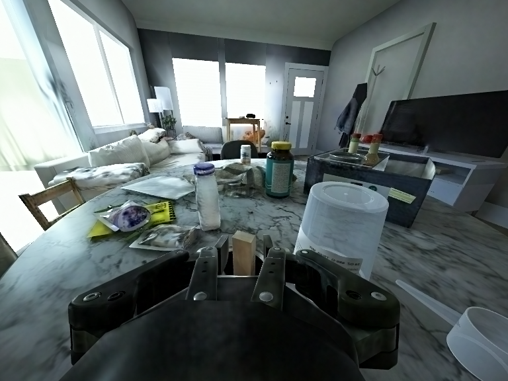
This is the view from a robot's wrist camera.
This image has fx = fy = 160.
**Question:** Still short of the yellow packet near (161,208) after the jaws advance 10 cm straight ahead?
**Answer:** yes

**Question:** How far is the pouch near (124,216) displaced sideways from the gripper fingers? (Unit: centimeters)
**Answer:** Maybe 25.6 cm left.

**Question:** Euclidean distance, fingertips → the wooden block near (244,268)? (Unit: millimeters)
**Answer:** My estimate: 57 mm.

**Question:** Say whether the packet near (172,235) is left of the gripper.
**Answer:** yes

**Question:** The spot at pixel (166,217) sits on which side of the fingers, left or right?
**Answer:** My answer: left.

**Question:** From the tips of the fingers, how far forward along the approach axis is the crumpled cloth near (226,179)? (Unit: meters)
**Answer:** 0.389 m.

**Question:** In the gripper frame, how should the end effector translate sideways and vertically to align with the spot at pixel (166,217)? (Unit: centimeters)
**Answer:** Aligning the claw with the spot at pixel (166,217) in the gripper's frame takes 19.8 cm left and 1.8 cm down.

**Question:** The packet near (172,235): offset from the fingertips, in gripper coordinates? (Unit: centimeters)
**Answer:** It's 13.9 cm left, 3.3 cm down and 13.3 cm forward.

